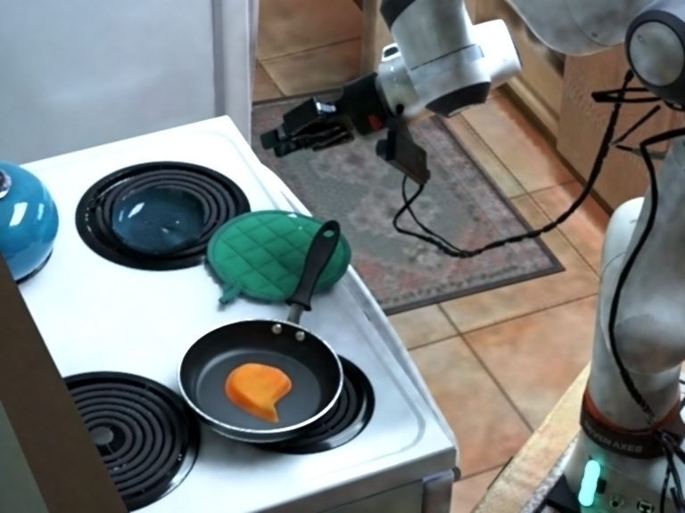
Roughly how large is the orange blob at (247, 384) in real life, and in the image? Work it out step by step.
Physical size: about 7.0 cm
Edge pixels: (228, 377), (280, 397)
Size in the image = sqrt((280 - 228)^2 + (397 - 377)^2) = 56 px
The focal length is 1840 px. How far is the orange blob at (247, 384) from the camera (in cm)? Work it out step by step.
Distance from the camera = focal length * physical size / size in the image = 1840 * 7.0 / 56 = 230.0 cm
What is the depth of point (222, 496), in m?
2.191
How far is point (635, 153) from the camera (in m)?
2.087
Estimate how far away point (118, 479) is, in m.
2.196
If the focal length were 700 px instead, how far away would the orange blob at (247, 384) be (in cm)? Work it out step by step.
Distance from the camera = focal length * physical size / size in the image = 700 * 7.0 / 56 = 87.5 cm
